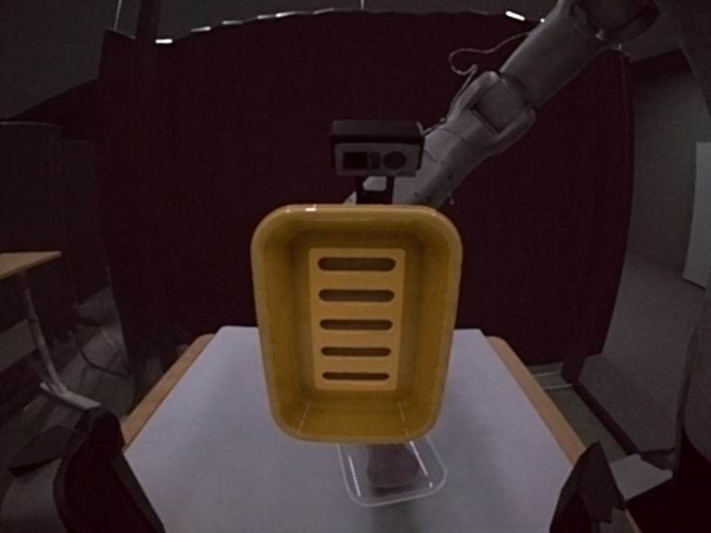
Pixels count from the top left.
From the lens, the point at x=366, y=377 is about 18.8 centimetres away.
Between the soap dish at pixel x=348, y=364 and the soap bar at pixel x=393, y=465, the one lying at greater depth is the soap bar.
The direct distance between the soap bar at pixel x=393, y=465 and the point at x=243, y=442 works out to 17.1 centimetres.
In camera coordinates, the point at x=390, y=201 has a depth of 28.5 centimetres.
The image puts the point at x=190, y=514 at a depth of 21.4 centimetres.
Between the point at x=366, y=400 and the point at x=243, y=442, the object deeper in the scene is the point at x=243, y=442.
